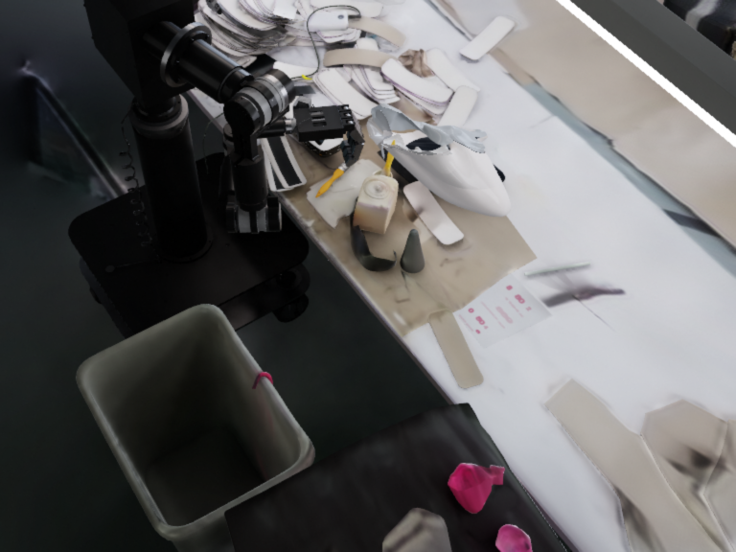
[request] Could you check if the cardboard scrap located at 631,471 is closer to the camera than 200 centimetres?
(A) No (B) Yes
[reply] A
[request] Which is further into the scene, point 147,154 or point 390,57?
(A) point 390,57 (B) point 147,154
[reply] A
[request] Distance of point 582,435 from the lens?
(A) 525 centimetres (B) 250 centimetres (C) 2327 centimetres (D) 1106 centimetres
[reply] B
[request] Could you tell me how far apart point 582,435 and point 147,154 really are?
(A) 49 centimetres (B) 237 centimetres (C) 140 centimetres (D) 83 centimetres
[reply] C
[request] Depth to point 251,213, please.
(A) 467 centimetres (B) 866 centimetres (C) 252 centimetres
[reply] C
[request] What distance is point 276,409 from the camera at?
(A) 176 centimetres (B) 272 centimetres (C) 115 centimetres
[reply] B
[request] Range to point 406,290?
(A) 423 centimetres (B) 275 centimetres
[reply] B
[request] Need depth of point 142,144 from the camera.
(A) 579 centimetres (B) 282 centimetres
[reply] B
